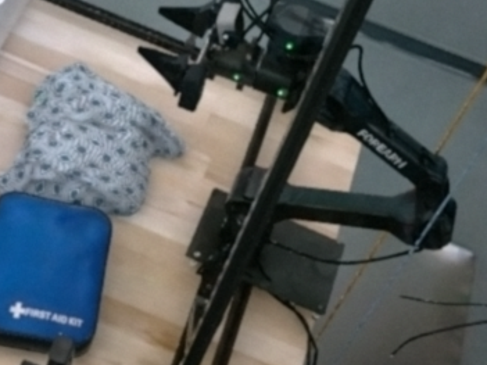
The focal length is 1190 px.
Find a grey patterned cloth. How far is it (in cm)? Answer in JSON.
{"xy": [114, 150], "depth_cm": 180.5}
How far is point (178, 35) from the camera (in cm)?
333.6
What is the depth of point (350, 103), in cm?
152.6
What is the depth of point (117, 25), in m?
2.079
